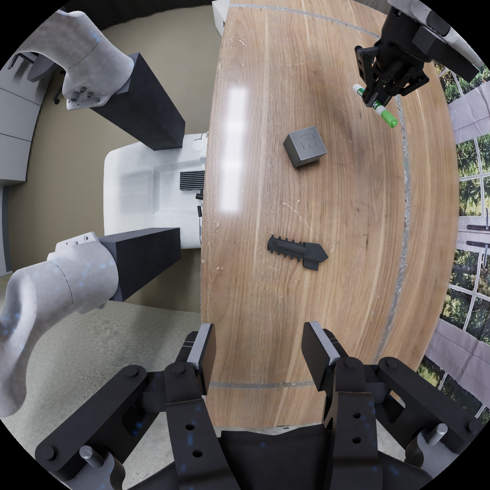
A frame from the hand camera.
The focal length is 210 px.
The TCP must translate sideways to align with the dark grey block, by 100 millimetres right.
The TCP must translate sideways to align with the surface at (231, 174), by 33 millimetres left.
The TCP must translate sideways to align with the surface at (357, 297), by 245 millimetres right.
The TCP must translate sideways to align with the surface at (245, 289), by 7 millimetres left.
